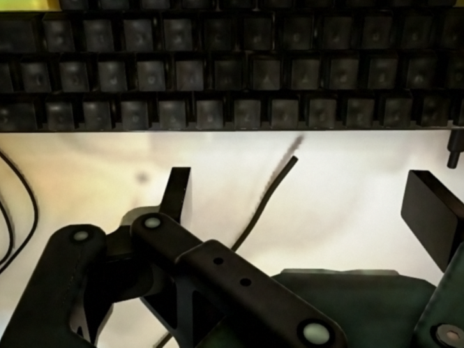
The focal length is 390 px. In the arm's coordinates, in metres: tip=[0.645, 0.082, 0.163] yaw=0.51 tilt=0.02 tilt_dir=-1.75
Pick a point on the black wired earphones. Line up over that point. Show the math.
Black wired earphones: at (9, 263)
Going straight down, the gripper lands at: (276, 119)
Error right in the image ≈ -0.185 m
Error up in the image ≈ -0.111 m
Image right, in the arm's axes = (cos(yaw), sin(yaw)) = (cos(0.51), sin(0.51)) = (0.873, 0.488)
Image up, in the arm's axes = (-sin(yaw), cos(yaw)) = (-0.488, 0.873)
Move = error right × image right + error up × image up = -0.185 × (0.873, 0.488) + (-0.111) × (-0.488, 0.873) = (-0.107, -0.187) m
Goal = tip + move = (0.645, 0.082) + (-0.107, -0.187) = (0.538, -0.105) m
Length of the move = √((-0.107)² + (-0.187)²) = 0.215 m
Lined up to begin with (within 0.02 m)? 0.215 ≥ 0.02, so no
